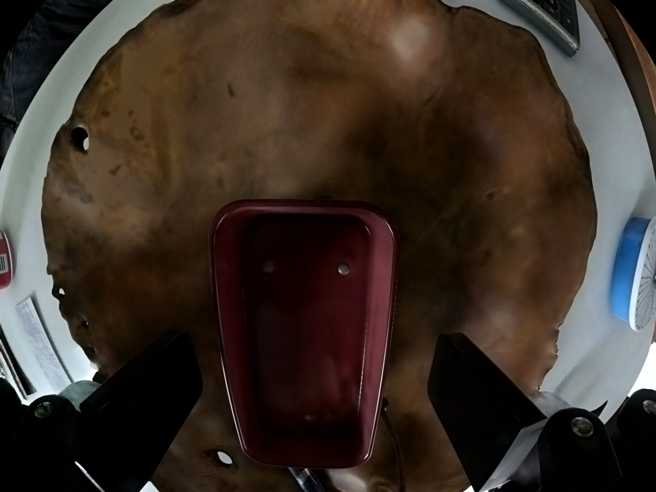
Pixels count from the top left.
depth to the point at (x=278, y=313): 8.2 cm.
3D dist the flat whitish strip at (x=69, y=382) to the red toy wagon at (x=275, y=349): 25.5 cm.
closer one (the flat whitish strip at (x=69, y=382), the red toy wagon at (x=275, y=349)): The red toy wagon.
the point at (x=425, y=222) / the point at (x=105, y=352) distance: 14.8 cm.
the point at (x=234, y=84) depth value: 7.0 cm.
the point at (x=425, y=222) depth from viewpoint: 10.1 cm.
